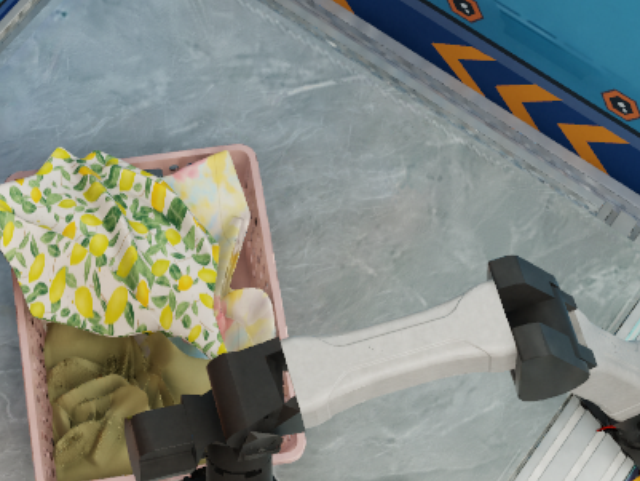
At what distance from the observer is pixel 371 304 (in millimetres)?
1957

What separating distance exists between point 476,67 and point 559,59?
137mm

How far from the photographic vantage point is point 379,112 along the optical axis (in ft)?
6.73

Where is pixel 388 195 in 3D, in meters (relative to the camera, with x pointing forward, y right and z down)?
(2.010, 0.073, -0.048)

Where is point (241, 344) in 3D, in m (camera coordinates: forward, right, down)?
(1.882, -0.078, 0.104)

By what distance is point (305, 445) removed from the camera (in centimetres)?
181.3

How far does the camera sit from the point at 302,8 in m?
2.12

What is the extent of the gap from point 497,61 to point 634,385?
47.1cm

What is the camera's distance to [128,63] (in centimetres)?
206.1

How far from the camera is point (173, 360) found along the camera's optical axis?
182.5 cm

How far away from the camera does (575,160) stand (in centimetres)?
207.7

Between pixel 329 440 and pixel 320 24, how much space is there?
49.0 cm

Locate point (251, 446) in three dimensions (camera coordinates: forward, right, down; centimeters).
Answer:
(150.5, -5.5, 16.5)

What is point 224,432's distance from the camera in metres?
1.50

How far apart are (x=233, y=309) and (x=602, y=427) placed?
39.5 cm

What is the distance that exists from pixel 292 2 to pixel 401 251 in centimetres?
34.4

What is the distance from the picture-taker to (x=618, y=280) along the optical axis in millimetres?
1982
